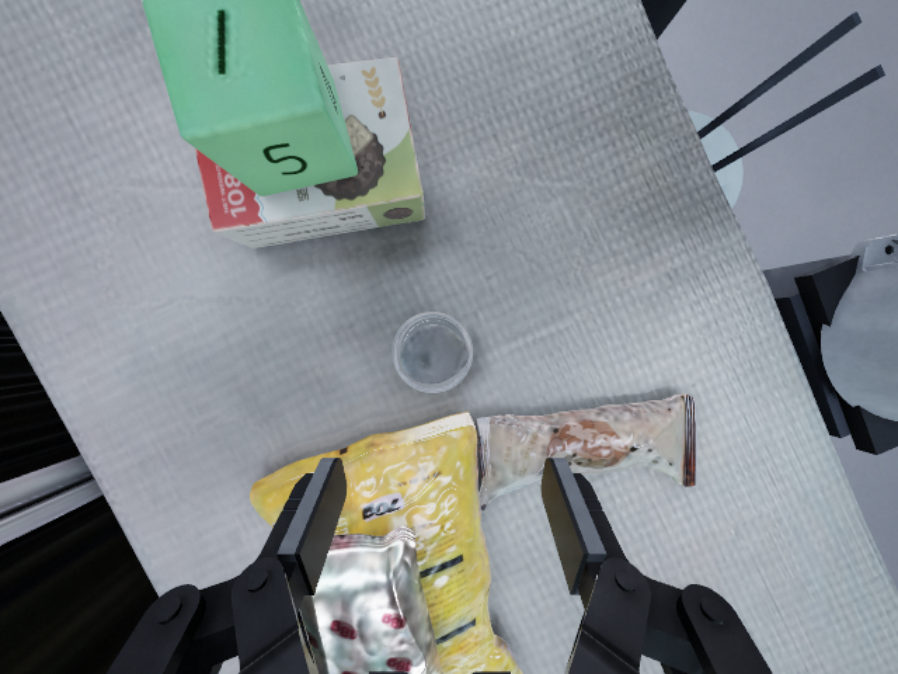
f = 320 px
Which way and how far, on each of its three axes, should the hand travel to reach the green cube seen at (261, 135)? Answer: Approximately 9.4 centimetres to the left, 12.6 centimetres up and 9.6 centimetres forward.
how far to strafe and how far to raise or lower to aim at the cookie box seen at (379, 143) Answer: 4.7 centimetres to the left and 12.8 centimetres up to line up with the cookie box seen at (379, 143).
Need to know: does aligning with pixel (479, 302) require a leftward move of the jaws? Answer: No
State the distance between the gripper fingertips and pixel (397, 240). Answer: It's 20.1 centimetres.
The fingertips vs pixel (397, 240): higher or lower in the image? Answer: The fingertips are lower in the image.
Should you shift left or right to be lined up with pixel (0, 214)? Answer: Left, that's it.
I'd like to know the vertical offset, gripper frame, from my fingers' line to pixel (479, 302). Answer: Around 1.0 centimetres up, I think.
